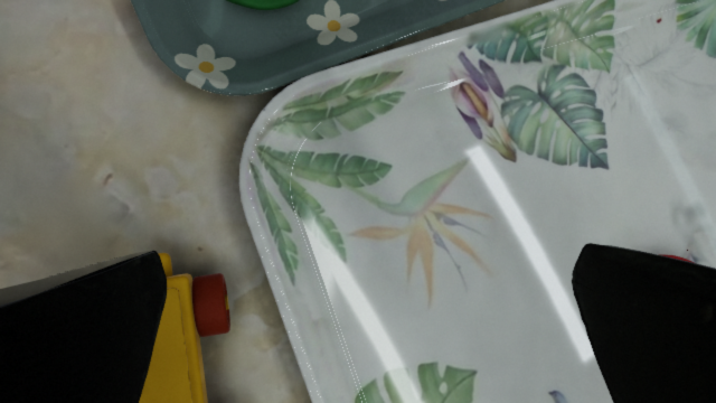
depth from camera for the point at [83, 40]
Answer in a sentence. Answer: The point at [83, 40] is at a depth of 0.264 metres.
Check whether the distance from the camera to the point at [697, 38] exceeds 0.79 metres. Answer: No
What's the spatial distance between the point at [612, 165] and the point at [699, 121]? Answer in a sentence. Answer: Going straight from the point at [612, 165] to the point at [699, 121] covers 0.064 metres.
